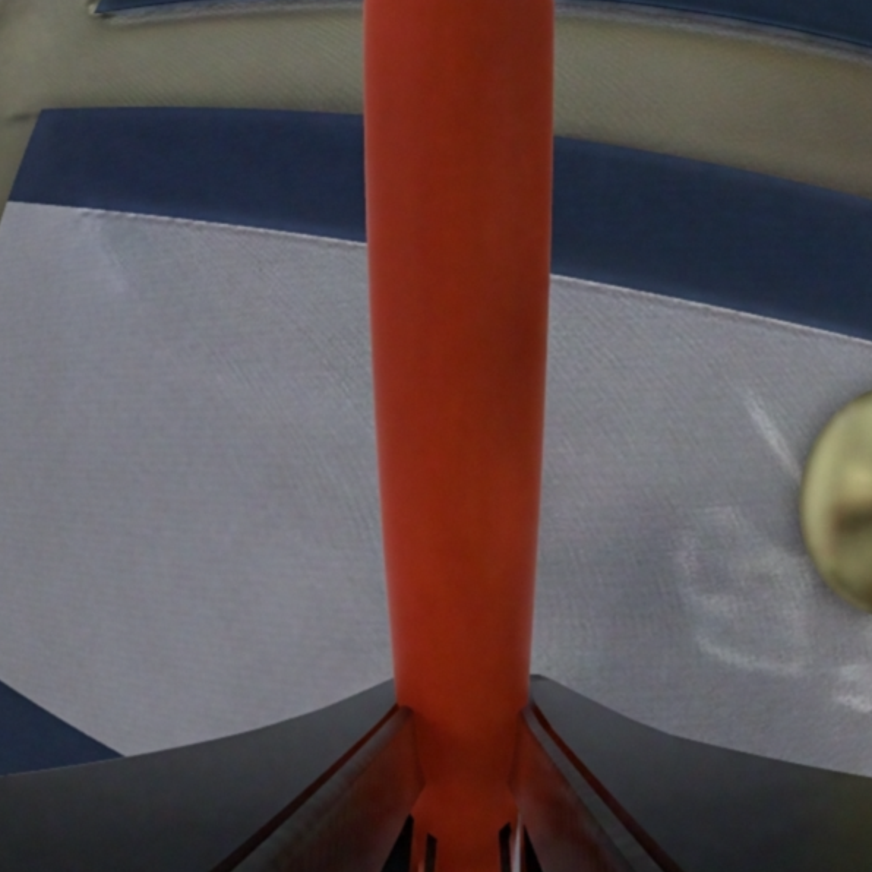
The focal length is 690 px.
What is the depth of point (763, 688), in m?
0.18
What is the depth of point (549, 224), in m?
0.04
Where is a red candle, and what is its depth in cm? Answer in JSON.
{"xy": [467, 585], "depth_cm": 4.6}
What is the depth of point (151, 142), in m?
0.25
